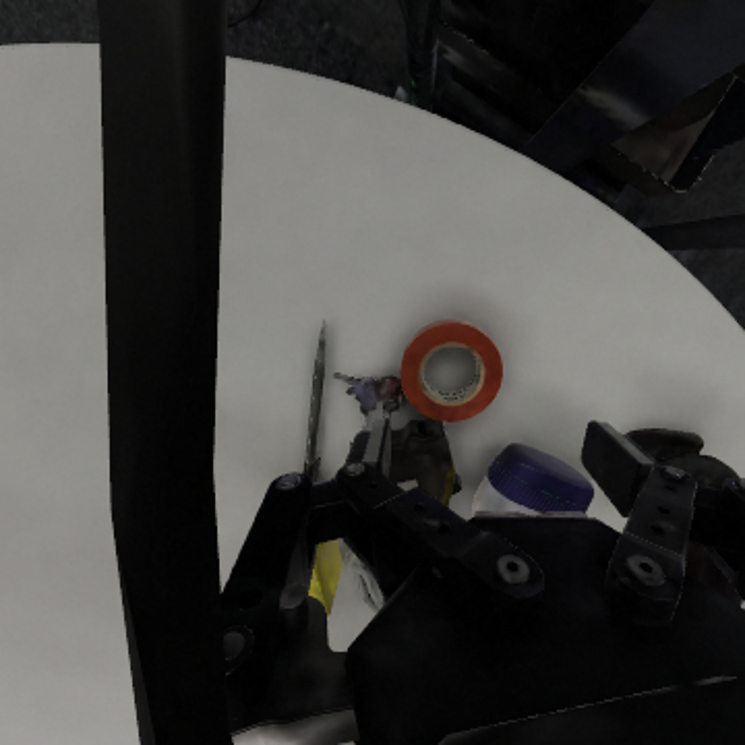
How about the red tape roll near <450, 406>, does it exceed 0.1 m across? (Y/N)

N

What's the depth of the red tape roll near <450, 406> in this frame?

roughly 0.233 m

